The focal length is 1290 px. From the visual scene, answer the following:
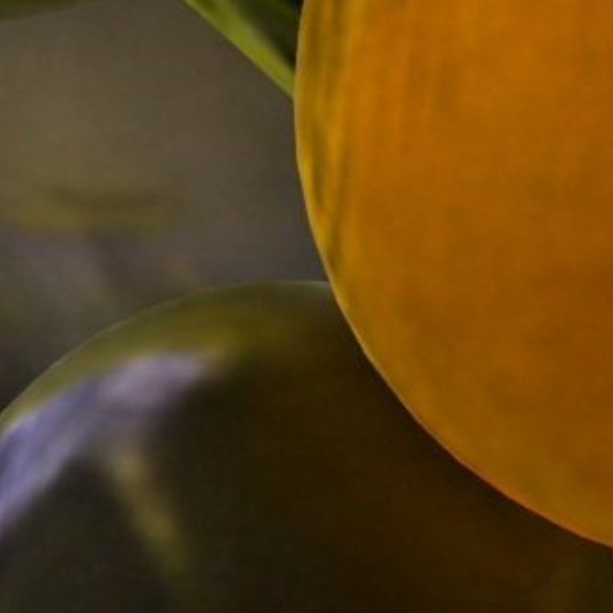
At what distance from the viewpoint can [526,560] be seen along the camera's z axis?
0.253 feet

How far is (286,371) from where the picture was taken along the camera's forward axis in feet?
0.268

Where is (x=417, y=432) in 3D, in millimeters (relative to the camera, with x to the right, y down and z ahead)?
(7, 8, 79)

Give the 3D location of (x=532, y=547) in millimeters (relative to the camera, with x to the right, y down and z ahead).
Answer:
(14, 15, 78)

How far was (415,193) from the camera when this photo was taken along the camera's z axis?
58 millimetres

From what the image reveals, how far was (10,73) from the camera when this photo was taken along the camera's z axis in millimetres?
124

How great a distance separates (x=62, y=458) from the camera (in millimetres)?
81

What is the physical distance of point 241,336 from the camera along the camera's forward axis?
0.085 m

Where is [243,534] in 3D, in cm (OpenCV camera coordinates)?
(-0.4, 1.3, 7.4)

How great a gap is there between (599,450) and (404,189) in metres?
0.014

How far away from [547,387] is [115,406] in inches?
1.35

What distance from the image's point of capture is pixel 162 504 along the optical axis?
2.98 inches

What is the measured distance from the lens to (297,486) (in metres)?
0.075

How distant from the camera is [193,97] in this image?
0.381 feet
